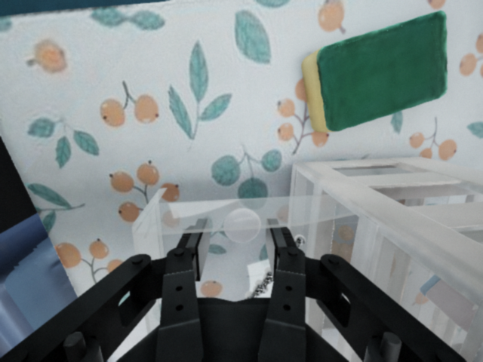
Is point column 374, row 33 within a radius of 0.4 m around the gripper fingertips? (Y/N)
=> Y
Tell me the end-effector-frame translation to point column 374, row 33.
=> right: 0.109 m, up: 0.139 m, forward: 0.072 m
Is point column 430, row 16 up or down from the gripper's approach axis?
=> up
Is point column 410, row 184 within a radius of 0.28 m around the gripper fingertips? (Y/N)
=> Y
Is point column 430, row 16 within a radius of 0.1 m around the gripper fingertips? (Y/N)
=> N
